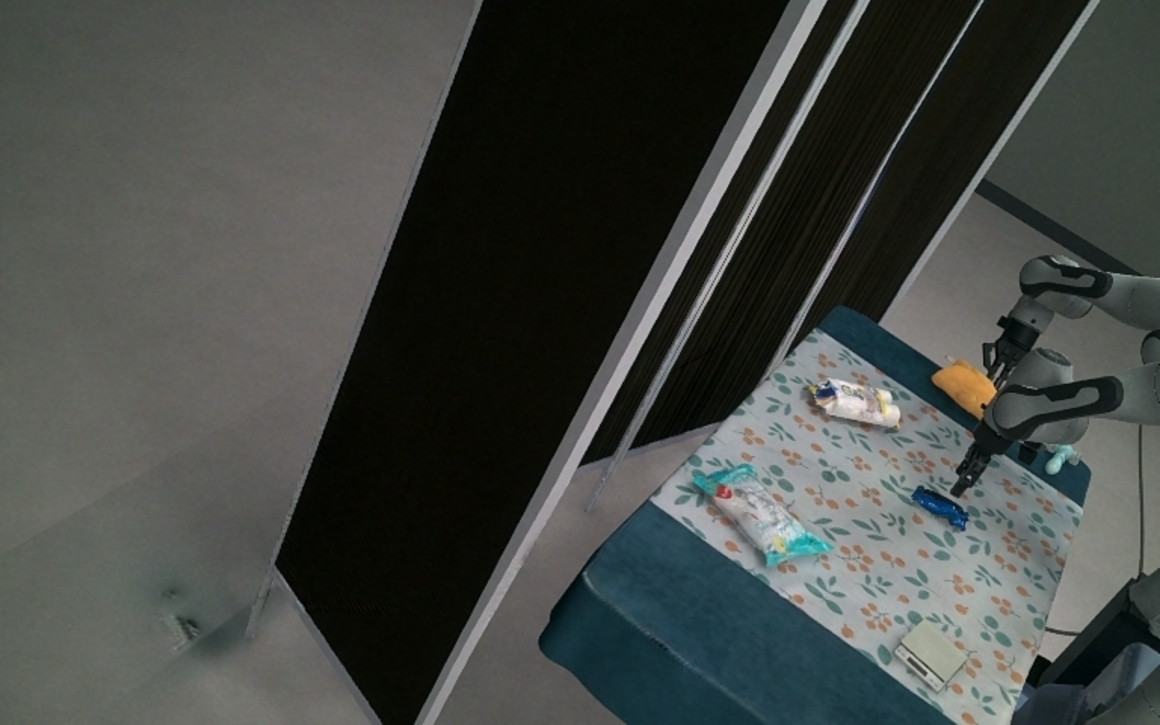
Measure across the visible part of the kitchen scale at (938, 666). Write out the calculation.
Actual span ≈ 10.1 cm
Opposite edges: (906, 635), (953, 676)
Span in pixels = √((953 - 906)² + (676 - 635)²) = 62 px
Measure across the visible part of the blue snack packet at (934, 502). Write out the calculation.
Actual span ≈ 11.8 cm
Opposite edges: (914, 491), (966, 521)
Span in pixels = √((966 - 914)² + (521 - 491)²) = 60 px
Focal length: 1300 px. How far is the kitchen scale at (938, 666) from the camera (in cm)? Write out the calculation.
Distance from the camera = focal length · actual span / span in pixels = 1300 · 10.1 / 62 = 211.8 cm
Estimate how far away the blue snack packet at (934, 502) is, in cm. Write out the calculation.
Distance from the camera = focal length · actual span / span in pixels = 1300 · 11.8 / 60 = 255.7 cm
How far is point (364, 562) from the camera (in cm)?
229.4
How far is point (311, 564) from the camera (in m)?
2.42
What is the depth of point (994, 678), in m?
2.27
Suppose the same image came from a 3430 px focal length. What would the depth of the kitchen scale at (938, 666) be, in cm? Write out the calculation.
Distance from the camera = focal length · actual span / span in pixels = 3430 · 10.1 / 62 = 558.8 cm
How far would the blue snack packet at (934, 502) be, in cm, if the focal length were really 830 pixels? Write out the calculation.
Distance from the camera = focal length · actual span / span in pixels = 830 · 11.8 / 60 = 163.2 cm
